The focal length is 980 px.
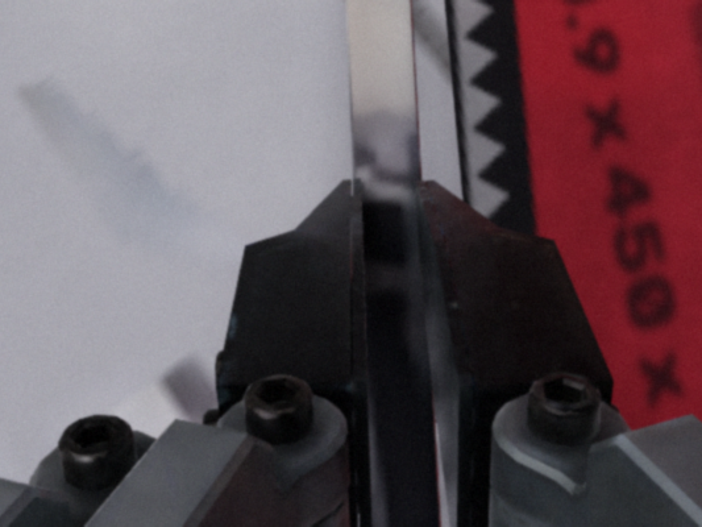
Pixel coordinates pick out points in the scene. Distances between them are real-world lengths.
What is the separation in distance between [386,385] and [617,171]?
0.235ft

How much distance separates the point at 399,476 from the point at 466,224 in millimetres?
36

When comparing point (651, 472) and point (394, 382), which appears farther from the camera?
point (394, 382)

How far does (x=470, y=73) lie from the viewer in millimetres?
181

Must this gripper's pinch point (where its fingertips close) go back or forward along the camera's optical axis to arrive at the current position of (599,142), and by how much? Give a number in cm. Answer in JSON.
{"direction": "forward", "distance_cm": 3.9}

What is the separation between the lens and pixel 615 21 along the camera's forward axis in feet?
0.599

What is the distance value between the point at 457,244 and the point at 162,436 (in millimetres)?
49

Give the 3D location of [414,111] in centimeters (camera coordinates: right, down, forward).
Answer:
(0.9, -2.1, 13.7)

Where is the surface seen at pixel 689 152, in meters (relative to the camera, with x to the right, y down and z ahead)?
(0.061, -0.020, 0.177)

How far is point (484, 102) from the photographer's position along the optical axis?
18.0 cm

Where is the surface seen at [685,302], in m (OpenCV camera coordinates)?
(0.058, 0.007, 0.171)

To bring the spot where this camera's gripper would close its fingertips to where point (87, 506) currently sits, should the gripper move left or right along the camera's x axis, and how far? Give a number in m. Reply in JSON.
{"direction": "left", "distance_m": 0.023}

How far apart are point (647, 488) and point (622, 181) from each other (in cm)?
12.5

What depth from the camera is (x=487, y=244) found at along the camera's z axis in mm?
102

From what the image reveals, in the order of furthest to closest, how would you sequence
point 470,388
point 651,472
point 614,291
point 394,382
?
point 614,291 > point 394,382 > point 470,388 > point 651,472

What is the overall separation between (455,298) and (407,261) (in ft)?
0.132

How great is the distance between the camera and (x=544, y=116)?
7.05 inches

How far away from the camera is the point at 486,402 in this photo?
0.080 metres

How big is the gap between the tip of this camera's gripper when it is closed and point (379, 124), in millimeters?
10

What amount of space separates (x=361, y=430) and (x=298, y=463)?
14 millimetres

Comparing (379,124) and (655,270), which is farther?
(655,270)

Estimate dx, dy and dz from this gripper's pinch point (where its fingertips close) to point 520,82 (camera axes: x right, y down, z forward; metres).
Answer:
(0.026, -0.024, 0.042)

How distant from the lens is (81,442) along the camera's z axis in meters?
0.069

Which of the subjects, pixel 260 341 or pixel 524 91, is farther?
pixel 524 91

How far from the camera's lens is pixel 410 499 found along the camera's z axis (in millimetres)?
125

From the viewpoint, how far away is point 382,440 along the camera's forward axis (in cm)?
12.7

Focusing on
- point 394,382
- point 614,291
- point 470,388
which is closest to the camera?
point 470,388
